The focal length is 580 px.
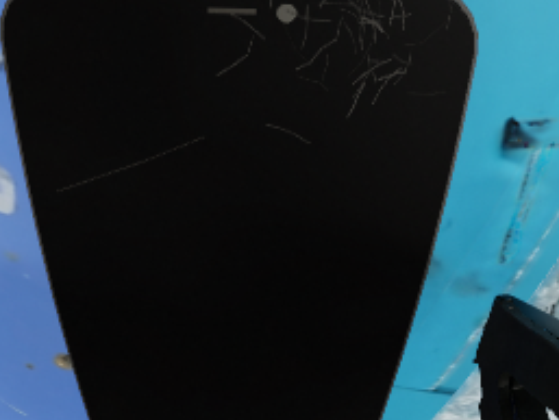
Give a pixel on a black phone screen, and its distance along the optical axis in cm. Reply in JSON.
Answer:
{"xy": [222, 249], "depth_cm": 10.1}

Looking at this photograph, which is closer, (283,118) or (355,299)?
(283,118)

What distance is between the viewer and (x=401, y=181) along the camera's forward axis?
93mm

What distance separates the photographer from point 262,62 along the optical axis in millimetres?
80

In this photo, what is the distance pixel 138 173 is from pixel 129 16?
0.086 feet

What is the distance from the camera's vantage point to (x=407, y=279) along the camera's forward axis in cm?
10.5

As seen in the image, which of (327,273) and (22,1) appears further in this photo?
(327,273)

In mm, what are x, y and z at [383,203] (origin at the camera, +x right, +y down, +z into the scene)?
(17, -1, 95)

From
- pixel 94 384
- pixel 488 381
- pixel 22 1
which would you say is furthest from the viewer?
pixel 94 384

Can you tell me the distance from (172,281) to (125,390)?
39 millimetres

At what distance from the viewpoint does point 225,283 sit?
0.346ft

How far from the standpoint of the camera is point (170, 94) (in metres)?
0.083

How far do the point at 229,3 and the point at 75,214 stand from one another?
46 millimetres

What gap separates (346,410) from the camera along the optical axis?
130 mm

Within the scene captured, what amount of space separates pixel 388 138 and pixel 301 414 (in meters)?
0.074

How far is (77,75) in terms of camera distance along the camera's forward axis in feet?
0.266

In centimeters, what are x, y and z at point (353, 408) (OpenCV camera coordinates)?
(1.7, 4.6, 13.0)

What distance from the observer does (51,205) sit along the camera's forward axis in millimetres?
95
